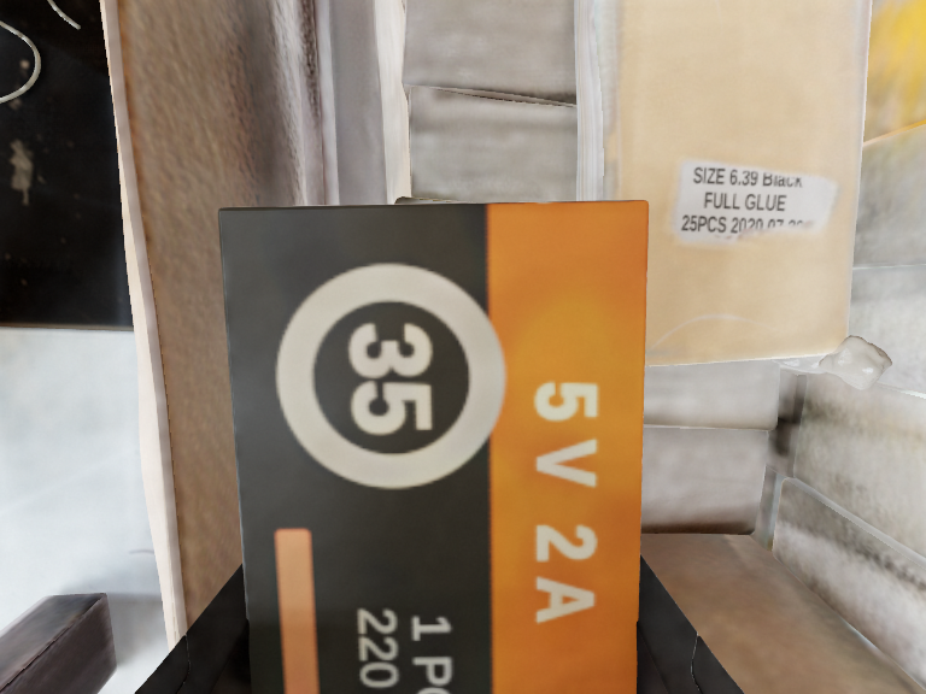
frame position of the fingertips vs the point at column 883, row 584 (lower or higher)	Higher.
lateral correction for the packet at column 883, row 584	Right.
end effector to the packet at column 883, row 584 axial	0.6 centimetres.
